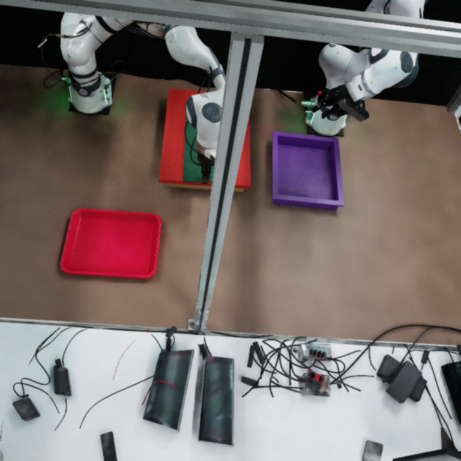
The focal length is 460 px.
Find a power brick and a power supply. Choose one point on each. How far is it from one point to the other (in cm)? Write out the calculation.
Power brick: pixel (404, 385), depth: about 153.1 cm
Power supply: pixel (212, 410), depth: about 143.2 cm
Gap across the image: about 63.1 cm
Depth gap = 153.1 - 143.2 = 9.9 cm
Straight-line distance = sqrt(gap across the image^2 + depth gap^2) = sqrt(63.1^2 + 9.9^2) = 63.9 cm
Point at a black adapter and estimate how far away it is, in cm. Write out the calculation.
Position in the image: (26, 412)
Edge pixels: (20, 399), (32, 418)
Apparent span = sqrt((32 - 20)^2 + (418 - 399)^2) = 22 px
True span: about 6.8 cm
Depth = focal length * true span / apparent span = 460 * 6.8 / 22 = 142.2 cm
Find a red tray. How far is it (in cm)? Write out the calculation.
Position in the image: (89, 238)
Edge pixels: (65, 240), (158, 247)
Apparent span = sqrt((158 - 65)^2 + (247 - 240)^2) = 93 px
True span: about 33.7 cm
Depth = focal length * true span / apparent span = 460 * 33.7 / 93 = 166.7 cm
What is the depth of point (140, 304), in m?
1.62
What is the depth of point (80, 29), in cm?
166.7
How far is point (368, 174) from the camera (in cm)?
202.8
